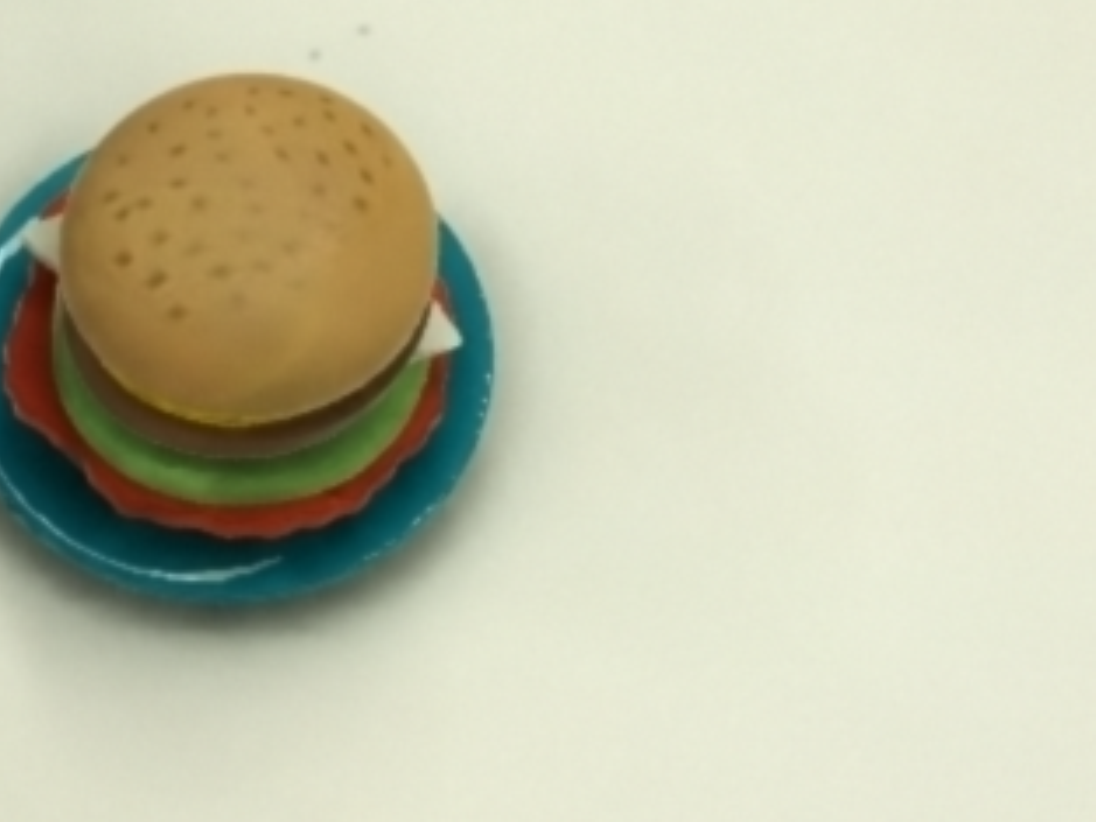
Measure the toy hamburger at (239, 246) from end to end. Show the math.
Physical size: about 6.6 cm
Edges: (56, 246), (437, 246)
Size in pixels = 437 - 56 = 381 px
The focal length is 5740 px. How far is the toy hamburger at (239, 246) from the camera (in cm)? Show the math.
Distance from the camera = focal length * physical size / size in pixels = 5740 * 6.6 / 381 = 99.4 cm
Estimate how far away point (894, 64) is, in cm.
108.2
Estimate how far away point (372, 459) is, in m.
1.016
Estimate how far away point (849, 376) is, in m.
1.054
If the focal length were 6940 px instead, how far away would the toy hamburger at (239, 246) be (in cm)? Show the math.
Distance from the camera = focal length * physical size / size in pixels = 6940 * 6.6 / 381 = 120.2 cm
